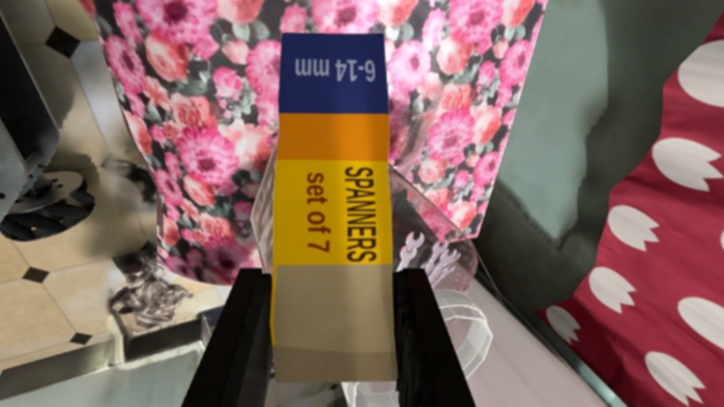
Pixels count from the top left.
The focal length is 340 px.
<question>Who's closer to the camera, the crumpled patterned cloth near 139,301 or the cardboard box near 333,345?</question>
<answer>The cardboard box.</answer>
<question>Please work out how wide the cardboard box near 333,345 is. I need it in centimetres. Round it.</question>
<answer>About 4 centimetres.</answer>
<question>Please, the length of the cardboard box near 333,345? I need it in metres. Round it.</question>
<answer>About 0.11 metres.</answer>
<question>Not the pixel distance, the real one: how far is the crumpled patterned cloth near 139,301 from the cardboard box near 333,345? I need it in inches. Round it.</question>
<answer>About 48 inches.</answer>
